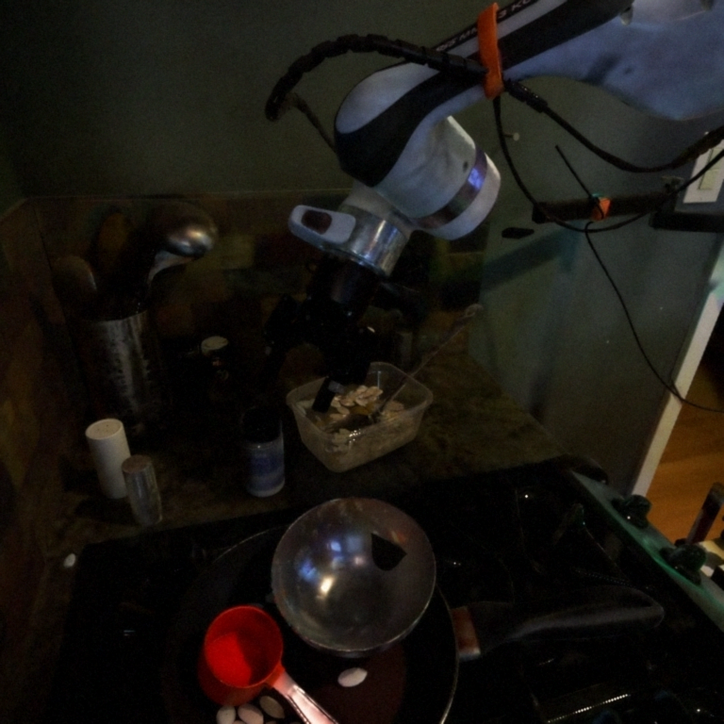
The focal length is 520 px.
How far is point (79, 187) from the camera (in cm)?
64.6
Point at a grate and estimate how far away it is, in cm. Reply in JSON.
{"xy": [431, 515], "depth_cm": 51.9}
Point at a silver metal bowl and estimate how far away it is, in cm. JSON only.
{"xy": [320, 568], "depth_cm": 42.8}
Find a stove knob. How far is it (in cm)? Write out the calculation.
Location: (694, 554)
Edges: (676, 572), (695, 545)
Span in the image = √((695 - 676)² + (572 - 545)²) = 33 px
True span ≈ 3.6 cm
Distance from the camera = focal length × true span / span in the image = 520 × 3.6 / 33 = 56.7 cm
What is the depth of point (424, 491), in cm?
62.1
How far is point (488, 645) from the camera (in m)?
0.35
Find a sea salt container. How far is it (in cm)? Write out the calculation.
Location: (257, 459)
Edges: (243, 467), (283, 463)
Span in the image = √((283 - 243)² + (467 - 463)²) = 40 px
True span ≈ 4.6 cm
Distance from the camera = focal length × true span / span in the image = 520 × 4.6 / 40 = 59.8 cm
